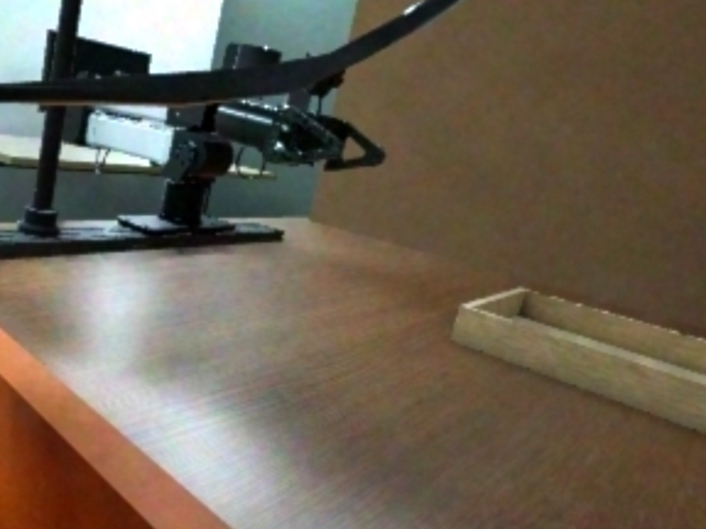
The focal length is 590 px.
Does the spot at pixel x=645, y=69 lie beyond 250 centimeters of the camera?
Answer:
No.
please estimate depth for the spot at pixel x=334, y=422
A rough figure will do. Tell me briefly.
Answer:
About 44 centimeters.
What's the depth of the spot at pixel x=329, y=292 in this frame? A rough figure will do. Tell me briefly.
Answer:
79 centimeters, roughly.
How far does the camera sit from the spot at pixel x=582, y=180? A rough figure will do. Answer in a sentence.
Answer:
It's about 119 centimeters away.
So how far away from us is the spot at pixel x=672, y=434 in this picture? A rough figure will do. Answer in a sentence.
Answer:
It's 62 centimeters away.
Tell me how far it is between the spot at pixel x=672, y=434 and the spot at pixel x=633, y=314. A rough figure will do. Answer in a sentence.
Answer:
I get 53 centimeters.
